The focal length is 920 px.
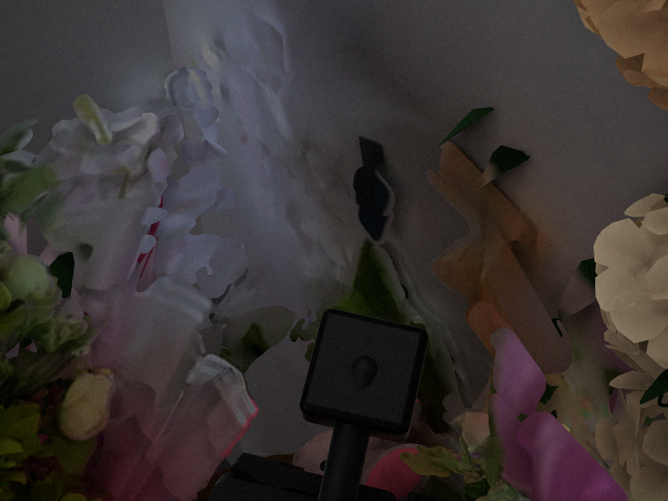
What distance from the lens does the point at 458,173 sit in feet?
1.279

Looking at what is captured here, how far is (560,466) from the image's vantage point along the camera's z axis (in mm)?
237

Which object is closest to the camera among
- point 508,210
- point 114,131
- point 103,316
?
point 508,210

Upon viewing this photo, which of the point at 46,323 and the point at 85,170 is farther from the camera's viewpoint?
the point at 85,170

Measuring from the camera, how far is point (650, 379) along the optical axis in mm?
292

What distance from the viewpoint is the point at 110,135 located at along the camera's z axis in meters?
0.467

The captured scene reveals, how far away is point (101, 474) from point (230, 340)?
8.6 cm

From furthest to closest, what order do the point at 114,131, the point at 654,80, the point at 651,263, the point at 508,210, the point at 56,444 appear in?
the point at 114,131 → the point at 56,444 → the point at 508,210 → the point at 651,263 → the point at 654,80

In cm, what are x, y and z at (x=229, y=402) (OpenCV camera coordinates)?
(-4.5, 6.6, 39.9)

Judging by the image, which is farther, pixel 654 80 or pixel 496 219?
pixel 496 219

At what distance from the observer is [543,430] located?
24.3cm

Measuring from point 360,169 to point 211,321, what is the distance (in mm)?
103

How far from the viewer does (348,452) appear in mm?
339

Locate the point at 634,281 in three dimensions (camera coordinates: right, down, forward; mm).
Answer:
(82, 8, 249)

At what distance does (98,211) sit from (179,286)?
0.063 meters

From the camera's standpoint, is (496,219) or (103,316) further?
(103,316)

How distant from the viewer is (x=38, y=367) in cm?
41.9

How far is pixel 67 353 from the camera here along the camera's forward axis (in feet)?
1.389

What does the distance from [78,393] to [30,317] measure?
0.129 ft

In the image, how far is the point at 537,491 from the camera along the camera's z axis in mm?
232

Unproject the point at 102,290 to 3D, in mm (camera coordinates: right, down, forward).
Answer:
(-110, 19, 444)

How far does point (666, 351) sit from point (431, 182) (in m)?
0.156

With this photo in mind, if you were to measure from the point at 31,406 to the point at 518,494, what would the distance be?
22.7 cm
